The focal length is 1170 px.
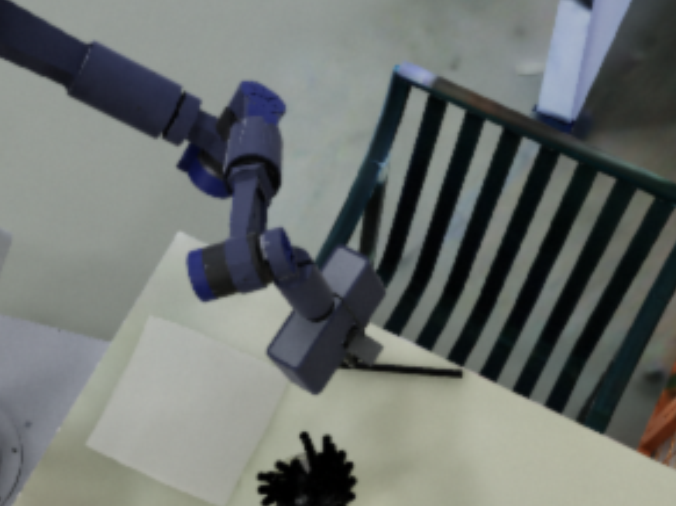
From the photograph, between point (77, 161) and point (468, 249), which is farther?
point (77, 161)

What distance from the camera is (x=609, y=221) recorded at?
1.758m

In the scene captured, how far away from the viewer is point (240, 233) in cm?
115.6

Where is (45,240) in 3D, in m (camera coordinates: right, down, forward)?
(-0.629, -0.027, 2.515)

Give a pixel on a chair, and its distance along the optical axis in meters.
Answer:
(670, 193), 1.658 meters

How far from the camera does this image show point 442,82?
1726mm

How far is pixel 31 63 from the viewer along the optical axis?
4.535 ft

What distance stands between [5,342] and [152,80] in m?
0.856

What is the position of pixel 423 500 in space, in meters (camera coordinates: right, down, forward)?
(0.115, 0.330, 1.559)

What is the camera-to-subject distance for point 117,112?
1.406 m

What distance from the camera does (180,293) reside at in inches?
65.84

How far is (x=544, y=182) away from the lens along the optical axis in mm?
1764

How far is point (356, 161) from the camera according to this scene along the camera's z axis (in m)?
2.582

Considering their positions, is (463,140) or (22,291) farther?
(22,291)

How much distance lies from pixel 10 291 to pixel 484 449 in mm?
1270

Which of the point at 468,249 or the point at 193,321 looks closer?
the point at 193,321

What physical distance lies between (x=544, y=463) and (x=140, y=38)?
1.551 m

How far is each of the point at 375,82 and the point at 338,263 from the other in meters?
1.427
